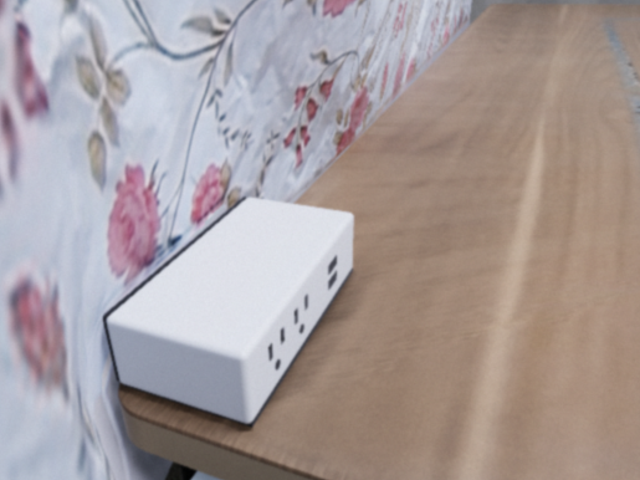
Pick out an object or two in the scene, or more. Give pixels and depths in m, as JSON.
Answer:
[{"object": "white box", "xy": [188, 352], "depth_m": 0.240}]

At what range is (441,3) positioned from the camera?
39.33 inches

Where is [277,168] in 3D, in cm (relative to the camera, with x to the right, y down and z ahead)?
(-3.3, -5.4, 44.0)

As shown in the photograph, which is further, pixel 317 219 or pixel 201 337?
pixel 317 219

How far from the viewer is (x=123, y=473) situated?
273 mm

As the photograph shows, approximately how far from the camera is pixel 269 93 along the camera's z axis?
1.263 feet

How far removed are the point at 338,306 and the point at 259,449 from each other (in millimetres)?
111

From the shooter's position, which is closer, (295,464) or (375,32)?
(295,464)

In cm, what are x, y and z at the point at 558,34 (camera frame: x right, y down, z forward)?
(42.1, -36.5, 107.7)

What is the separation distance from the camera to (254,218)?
338 millimetres

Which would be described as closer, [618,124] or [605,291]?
[605,291]

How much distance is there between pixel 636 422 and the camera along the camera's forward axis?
0.26 m

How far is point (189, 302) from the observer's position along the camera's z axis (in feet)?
0.86

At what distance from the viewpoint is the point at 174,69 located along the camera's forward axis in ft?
0.92

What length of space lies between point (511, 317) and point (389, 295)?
6.7 centimetres

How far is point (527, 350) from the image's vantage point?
30.2cm

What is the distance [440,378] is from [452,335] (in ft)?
0.12

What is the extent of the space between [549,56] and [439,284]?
69.2cm
